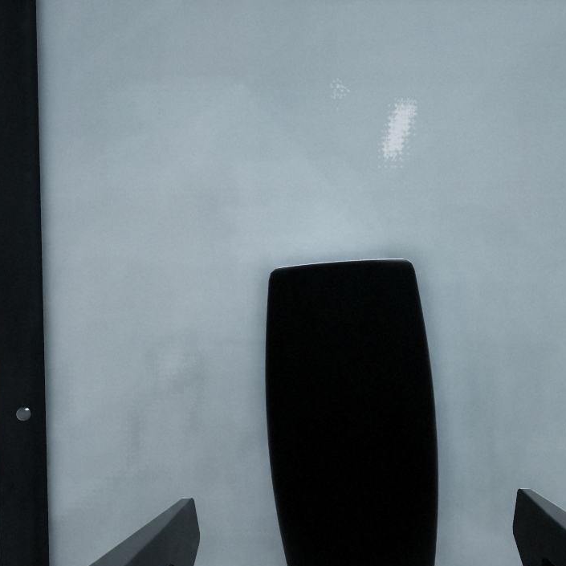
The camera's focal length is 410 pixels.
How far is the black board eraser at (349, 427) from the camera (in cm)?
12.6
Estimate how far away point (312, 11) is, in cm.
16.4
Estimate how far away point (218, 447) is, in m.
0.167
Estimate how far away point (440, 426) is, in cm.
16.5
